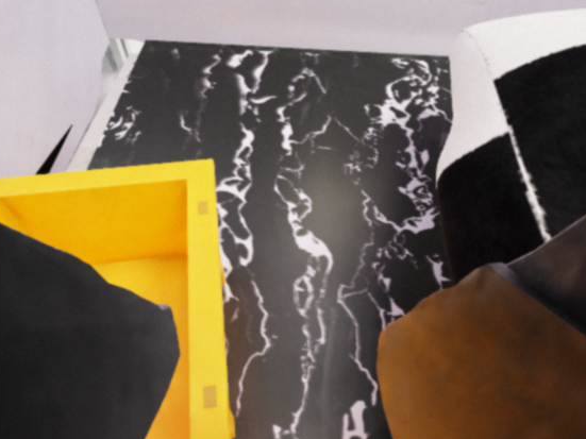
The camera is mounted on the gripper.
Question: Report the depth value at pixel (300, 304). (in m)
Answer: ~0.257 meters

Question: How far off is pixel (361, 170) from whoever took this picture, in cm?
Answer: ~32.3 centimeters

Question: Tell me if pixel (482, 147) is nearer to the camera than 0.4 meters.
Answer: yes

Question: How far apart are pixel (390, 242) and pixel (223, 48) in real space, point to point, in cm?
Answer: ~26.3 centimeters

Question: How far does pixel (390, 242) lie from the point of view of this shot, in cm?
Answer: ~28.6 centimeters

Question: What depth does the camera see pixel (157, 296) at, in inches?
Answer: ~10.0 inches

